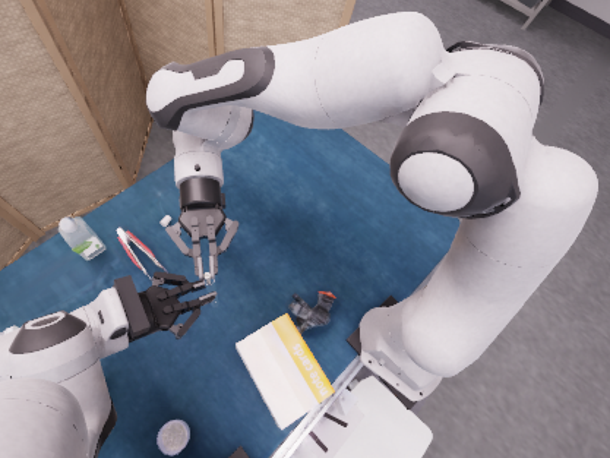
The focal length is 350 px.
Tell me whether the dark grey glove at (305,318) is closer to the camera than the spot at pixel (107,66). Yes or no?
yes
Tell me whether the spot at pixel (285,29) is closer to the camera than the spot at pixel (419,201). Yes or no?
no
Tell me whether the spot at pixel (347,95) is closer to the camera than the spot at pixel (477,123). Yes or no?
no
